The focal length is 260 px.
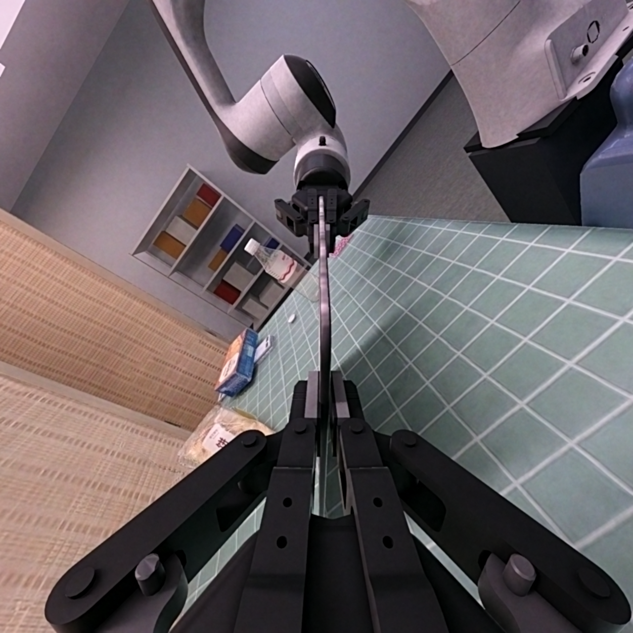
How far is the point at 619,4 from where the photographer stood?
345mm

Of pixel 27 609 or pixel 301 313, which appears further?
pixel 301 313

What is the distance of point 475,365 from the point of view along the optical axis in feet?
0.861

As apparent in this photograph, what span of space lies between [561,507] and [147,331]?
1.074 metres

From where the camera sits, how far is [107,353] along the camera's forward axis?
2.898ft

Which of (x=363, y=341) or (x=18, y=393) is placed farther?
(x=18, y=393)

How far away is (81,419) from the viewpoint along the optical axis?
521mm

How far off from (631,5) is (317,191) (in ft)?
1.680

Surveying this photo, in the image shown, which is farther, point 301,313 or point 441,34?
point 301,313

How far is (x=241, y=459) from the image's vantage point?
0.087 meters

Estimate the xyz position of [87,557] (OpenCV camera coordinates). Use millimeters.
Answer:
(-55, 58, 62)

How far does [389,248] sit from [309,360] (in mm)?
285

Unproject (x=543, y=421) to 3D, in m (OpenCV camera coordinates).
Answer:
(0.174, 0.080, 0.198)

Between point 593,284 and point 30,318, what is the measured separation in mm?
1253

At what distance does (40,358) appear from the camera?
81.4 centimetres

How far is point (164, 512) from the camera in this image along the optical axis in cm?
7.1

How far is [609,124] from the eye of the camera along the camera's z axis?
0.389m
